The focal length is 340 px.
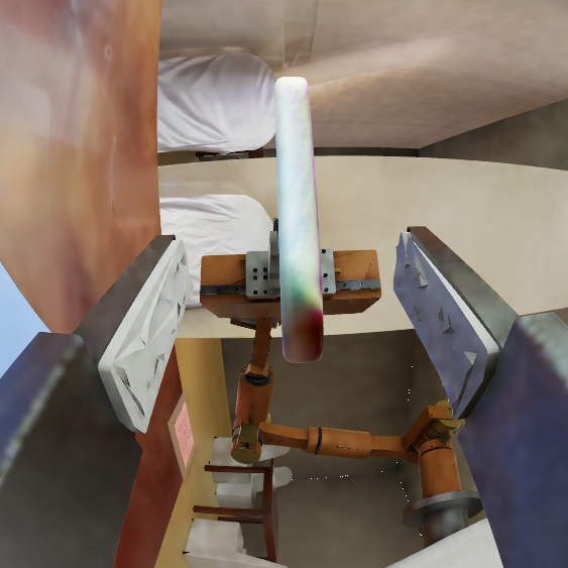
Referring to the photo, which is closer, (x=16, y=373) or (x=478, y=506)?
(x=16, y=373)

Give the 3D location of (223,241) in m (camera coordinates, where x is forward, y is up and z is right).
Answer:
(1.135, 0.144, -0.208)

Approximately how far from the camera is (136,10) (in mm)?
344

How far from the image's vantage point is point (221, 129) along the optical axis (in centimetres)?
117.4

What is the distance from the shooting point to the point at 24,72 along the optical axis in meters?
0.18

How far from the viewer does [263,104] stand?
3.886 feet

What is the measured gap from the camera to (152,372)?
5.0 centimetres

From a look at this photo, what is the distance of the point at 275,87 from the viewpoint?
9.1cm

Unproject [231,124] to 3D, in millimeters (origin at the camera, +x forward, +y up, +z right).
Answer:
(1175, 607, -202)

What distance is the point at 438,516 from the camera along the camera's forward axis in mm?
464

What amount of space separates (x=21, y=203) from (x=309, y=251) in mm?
252

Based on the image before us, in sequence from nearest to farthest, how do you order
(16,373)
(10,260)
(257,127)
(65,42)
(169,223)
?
(16,373) < (10,260) < (65,42) < (169,223) < (257,127)

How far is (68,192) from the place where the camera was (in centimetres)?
27.0

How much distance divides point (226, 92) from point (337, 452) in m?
1.25

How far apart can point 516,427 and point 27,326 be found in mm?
291

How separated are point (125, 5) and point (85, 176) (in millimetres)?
266

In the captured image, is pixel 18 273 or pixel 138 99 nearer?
pixel 18 273
